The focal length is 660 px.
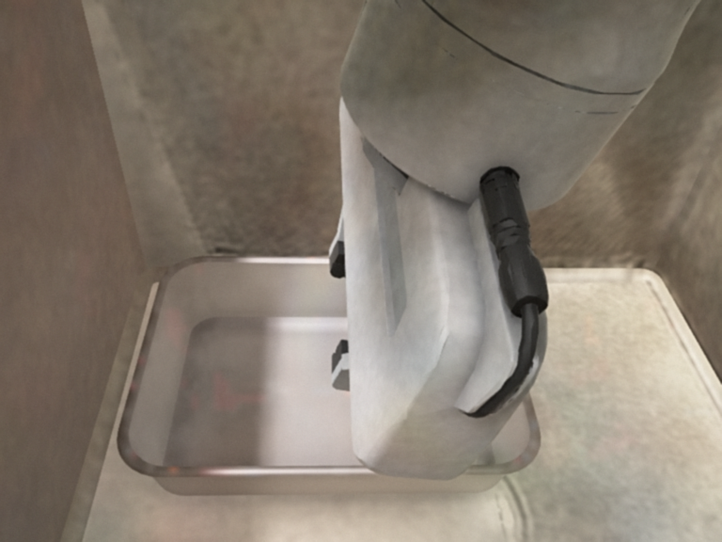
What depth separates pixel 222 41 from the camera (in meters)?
0.428

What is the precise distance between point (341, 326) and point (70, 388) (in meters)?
0.202

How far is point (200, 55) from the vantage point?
0.433 meters

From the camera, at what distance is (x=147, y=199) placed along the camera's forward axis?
50.5 centimetres

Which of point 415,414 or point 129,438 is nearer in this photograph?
point 415,414

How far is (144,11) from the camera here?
41.3 cm

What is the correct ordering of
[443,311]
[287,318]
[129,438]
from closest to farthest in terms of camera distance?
[443,311]
[129,438]
[287,318]

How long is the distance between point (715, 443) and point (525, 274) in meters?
0.376

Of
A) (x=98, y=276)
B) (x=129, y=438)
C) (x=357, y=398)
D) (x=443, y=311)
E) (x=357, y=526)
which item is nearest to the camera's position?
(x=443, y=311)

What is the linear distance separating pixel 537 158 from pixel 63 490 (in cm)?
33.3

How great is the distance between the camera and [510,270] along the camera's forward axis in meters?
0.165

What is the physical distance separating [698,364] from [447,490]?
0.239 m

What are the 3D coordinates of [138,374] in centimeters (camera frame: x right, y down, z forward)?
(-13.7, 6.3, 40.6)

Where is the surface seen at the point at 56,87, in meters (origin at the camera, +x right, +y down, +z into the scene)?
(-0.173, -0.104, 0.375)

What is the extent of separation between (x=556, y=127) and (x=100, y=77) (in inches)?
13.91

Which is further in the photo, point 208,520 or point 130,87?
point 130,87

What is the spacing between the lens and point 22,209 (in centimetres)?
33.0

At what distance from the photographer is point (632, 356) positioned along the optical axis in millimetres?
512

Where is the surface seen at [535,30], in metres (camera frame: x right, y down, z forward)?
(0.042, -0.058, 0.159)

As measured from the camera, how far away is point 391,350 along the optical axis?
0.649ft

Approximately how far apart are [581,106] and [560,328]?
382 millimetres

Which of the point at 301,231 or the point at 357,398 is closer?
the point at 357,398

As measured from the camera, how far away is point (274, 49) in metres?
0.433
